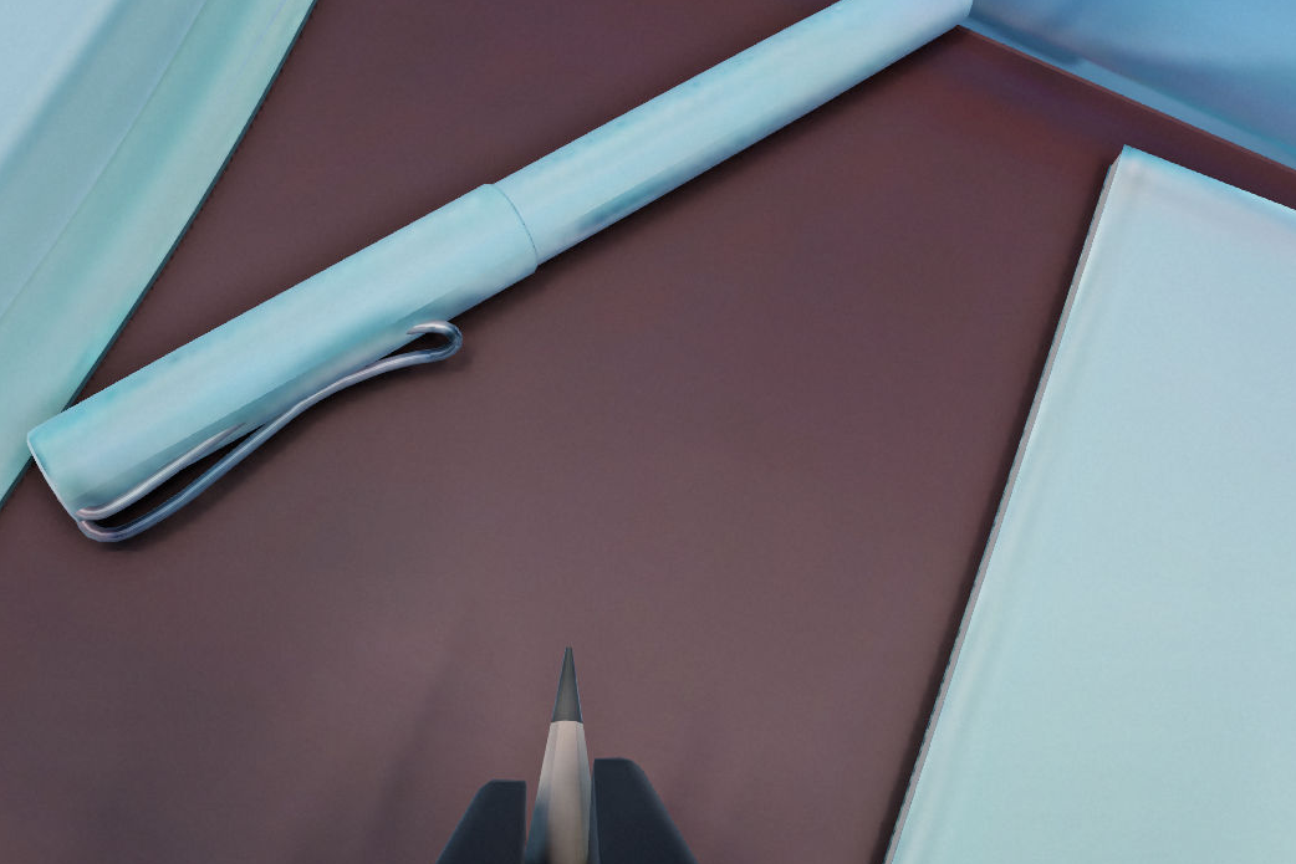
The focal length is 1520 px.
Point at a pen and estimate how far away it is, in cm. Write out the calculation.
Location: (769, 93)
Opposite edges: (721, 63), (762, 137)
Apparent size = √((762 − 721)² + (137 − 63)²) = 85 px
Physical size ≈ 1.1 cm
Depth = focal length × physical size / apparent size = 1520 × 1.1 / 85 = 19.7 cm
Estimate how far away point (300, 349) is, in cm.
18.1
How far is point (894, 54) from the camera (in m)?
0.21
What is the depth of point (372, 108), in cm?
20.9
